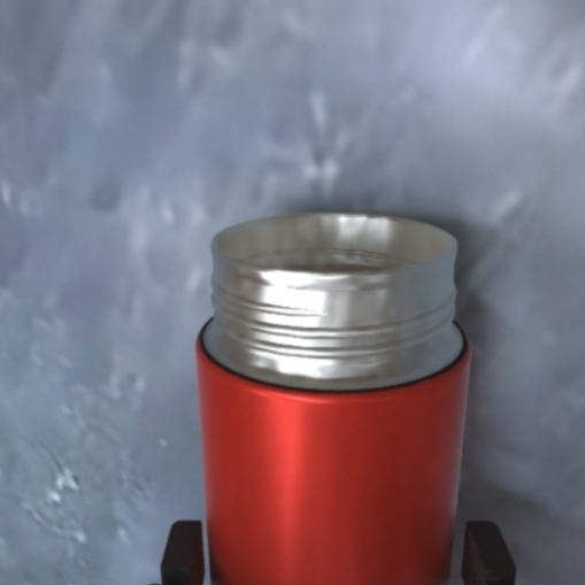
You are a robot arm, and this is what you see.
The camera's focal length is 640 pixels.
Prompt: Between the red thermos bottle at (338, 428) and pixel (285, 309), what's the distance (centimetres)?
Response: 2.6

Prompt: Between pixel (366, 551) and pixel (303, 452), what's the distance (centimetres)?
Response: 2.8

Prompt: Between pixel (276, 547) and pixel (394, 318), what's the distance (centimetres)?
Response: 5.7

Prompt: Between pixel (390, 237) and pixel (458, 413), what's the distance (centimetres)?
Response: 5.1

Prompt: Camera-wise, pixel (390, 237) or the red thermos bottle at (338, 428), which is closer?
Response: red thermos bottle at (338, 428)

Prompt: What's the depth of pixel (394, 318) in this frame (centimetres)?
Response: 12.8

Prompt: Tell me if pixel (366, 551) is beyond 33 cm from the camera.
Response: no

